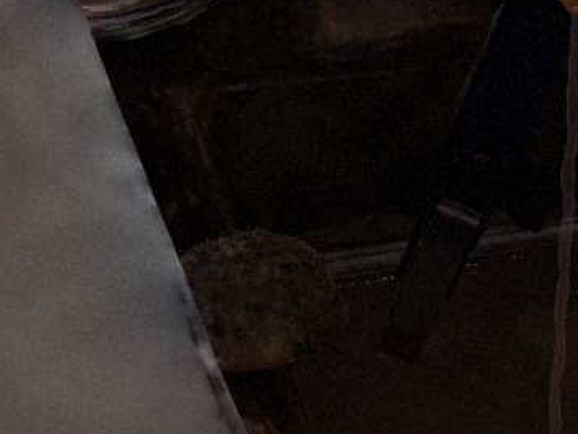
The estimated depth of the spot at x=2, y=60 from the camera is 6.8 ft.
Of the pair the spot at x=42, y=5 and the spot at x=457, y=63, the one farther out is the spot at x=457, y=63.
Measured from the camera, the farther of the spot at x=210, y=71 and the spot at x=109, y=143 is the spot at x=210, y=71.
distance from the spot at x=109, y=143 to the spot at x=457, y=63 is roughly 2.4 ft
The spot at x=175, y=221 sits 8.6 ft from the camera.
